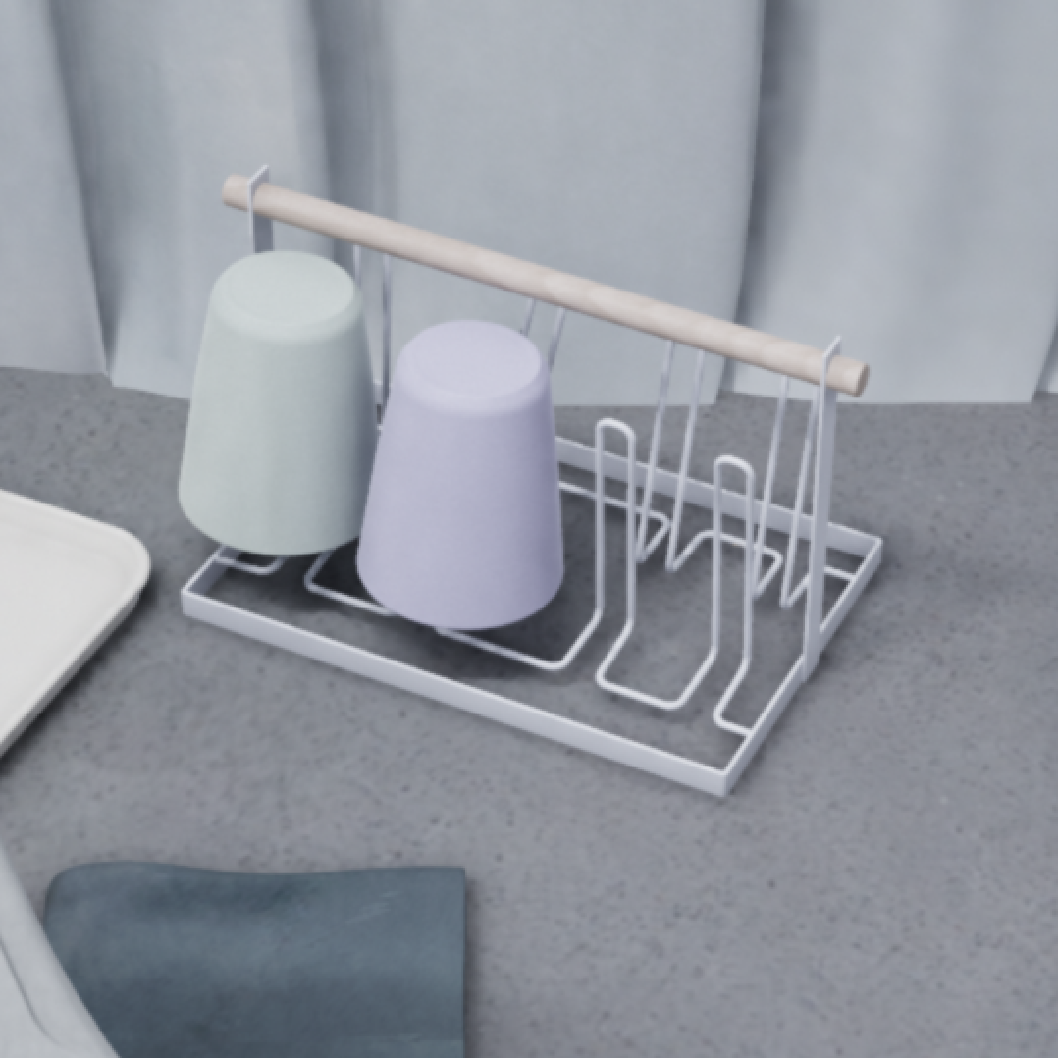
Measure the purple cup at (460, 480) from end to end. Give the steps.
True span: about 12.4 cm
Edges: (460, 320), (460, 630)
Span in pixels = 630 - 320 = 310 px
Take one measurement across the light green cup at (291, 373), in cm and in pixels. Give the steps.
True span: about 12.4 cm
Edges: (264, 555), (309, 253)
Span in pixels = sqrt((309 - 264)^2 + (555 - 253)^2) = 305 px
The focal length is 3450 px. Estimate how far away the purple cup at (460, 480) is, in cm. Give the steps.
Depth = focal length * true span / span in pixels = 3450 * 12.4 / 310 = 138.0 cm
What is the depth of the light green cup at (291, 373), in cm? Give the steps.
Depth = focal length * true span / span in pixels = 3450 * 12.4 / 305 = 140.3 cm
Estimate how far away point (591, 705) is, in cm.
141.6
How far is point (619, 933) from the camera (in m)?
1.319
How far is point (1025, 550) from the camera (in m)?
1.510
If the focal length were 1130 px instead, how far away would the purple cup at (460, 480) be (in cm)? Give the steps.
Depth = focal length * true span / span in pixels = 1130 * 12.4 / 310 = 45.2 cm
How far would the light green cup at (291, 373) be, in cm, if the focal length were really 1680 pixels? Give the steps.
Depth = focal length * true span / span in pixels = 1680 * 12.4 / 305 = 68.3 cm
